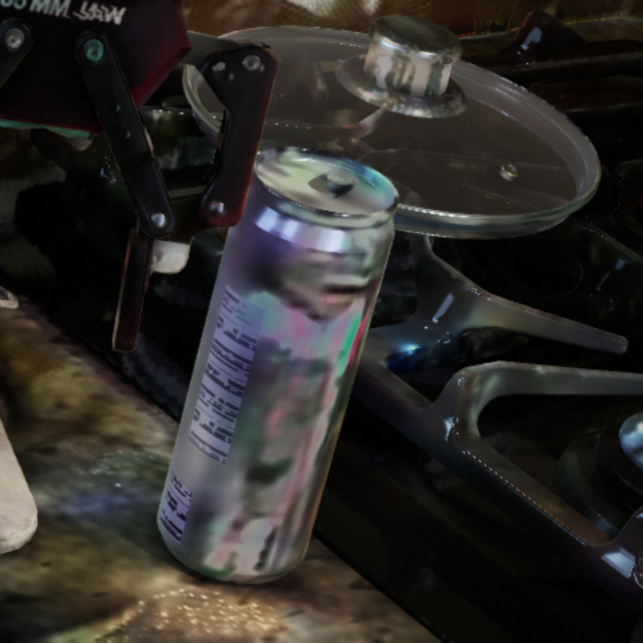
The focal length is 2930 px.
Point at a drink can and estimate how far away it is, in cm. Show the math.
Pixel: (279, 351)
Edges: (215, 578), (333, 152)
Span in the image = √((333 − 215)² + (578 − 152)²) = 442 px
Real span ≈ 16.1 cm
Distance = focal length × real span / span in the image = 2930 × 16.1 / 442 = 106.7 cm
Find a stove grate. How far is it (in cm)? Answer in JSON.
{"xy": [608, 275], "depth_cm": 128.3}
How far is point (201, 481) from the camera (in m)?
1.062
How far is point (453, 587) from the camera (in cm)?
110.4
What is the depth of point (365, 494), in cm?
115.1
